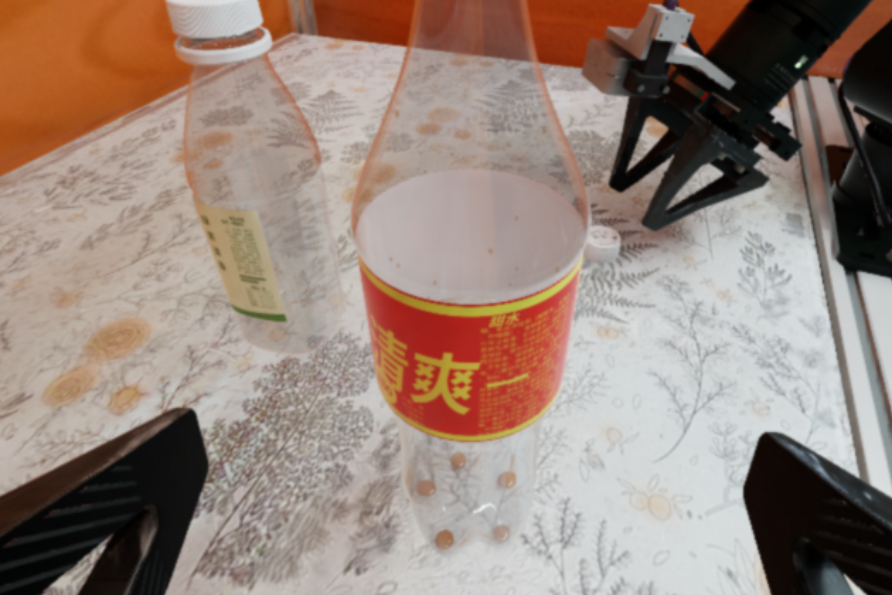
Would lining up on the larger plain white bottle cap at (x=220, y=0) mean heading right? Answer yes or no.
no
Up-down offset from the TCP line to the larger plain white bottle cap at (x=220, y=0), per the wrist camera? [m] No need to be exact. Reply in plain English.
Go 0.06 metres up.
how far in front of the tool tip is the clear bottle at (x=479, y=245), along the approach
[m] No need to be exact. Reply in plain English.
Still 0.06 metres.
Give the lateral move that would center the gripper on the surface at (x=184, y=10). [m] No need to be exact. Reply in plain English.
0.13 metres to the left, more or less.
Along the approach vector, what's the offset from the TCP to the larger plain white bottle cap at (x=220, y=0)? [m] No need to be exact. Reply in plain English.
About 0.19 metres.
how far up or down should you move the gripper, in its own frame, to line up on the clear bottle at (x=479, y=245)? [m] No need to be exact. Reply in plain English.
It's 0.01 metres up.
